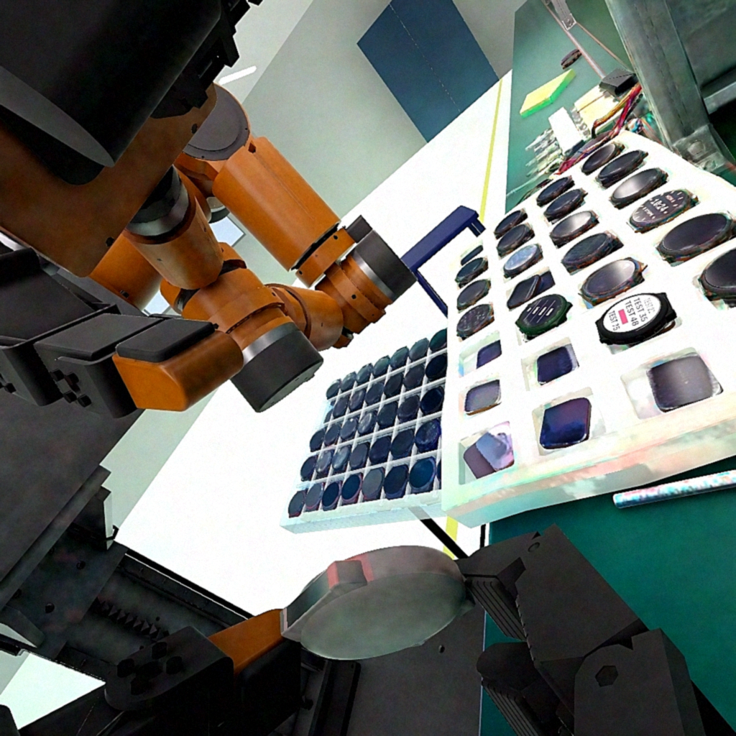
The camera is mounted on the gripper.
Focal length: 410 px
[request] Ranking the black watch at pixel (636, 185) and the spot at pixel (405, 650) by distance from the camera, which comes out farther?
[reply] spot at pixel (405, 650)
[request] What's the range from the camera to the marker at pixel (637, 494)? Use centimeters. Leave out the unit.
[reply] 29.0
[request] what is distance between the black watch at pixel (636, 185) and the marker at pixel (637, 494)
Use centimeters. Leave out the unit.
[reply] 37.6
